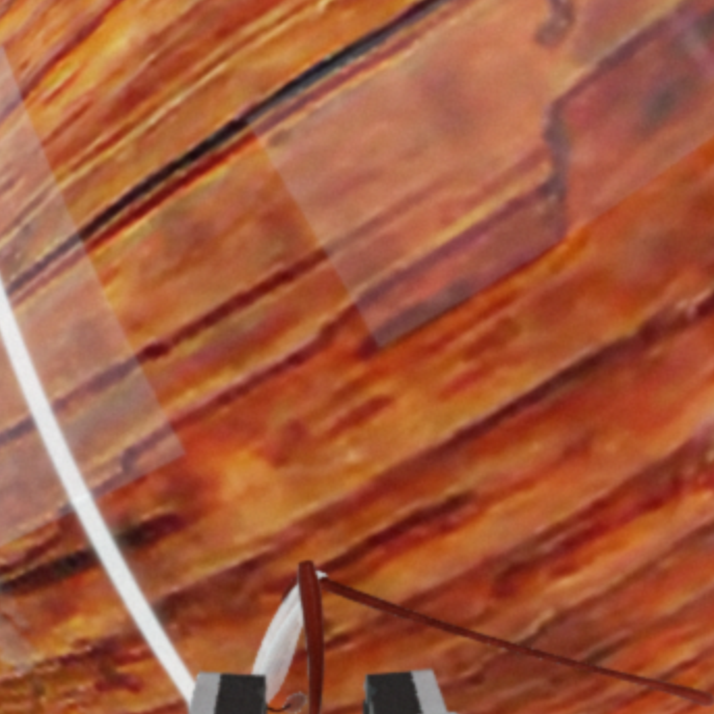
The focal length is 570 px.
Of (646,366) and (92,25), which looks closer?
(646,366)

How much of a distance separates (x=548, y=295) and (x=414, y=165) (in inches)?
1.91

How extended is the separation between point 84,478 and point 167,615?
0.054 m

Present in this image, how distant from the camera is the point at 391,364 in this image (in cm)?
14.9

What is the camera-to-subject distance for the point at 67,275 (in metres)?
0.165

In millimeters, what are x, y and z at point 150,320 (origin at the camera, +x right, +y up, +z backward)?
(-61, 10, -160)

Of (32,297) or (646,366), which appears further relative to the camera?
(32,297)

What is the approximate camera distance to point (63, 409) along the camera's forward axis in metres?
0.169

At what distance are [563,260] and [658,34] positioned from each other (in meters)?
0.066

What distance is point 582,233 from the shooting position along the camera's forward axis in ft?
0.444

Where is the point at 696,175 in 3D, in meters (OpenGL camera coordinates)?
(0.087, 0.043, -0.122)

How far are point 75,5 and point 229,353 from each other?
0.452ft

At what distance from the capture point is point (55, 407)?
0.170 meters

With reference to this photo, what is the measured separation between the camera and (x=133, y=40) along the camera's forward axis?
6.04 inches

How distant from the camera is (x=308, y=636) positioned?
113 mm

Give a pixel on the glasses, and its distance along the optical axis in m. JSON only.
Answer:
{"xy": [306, 592], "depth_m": 0.112}

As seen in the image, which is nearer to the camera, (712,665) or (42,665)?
(712,665)

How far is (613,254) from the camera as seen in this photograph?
0.439 ft
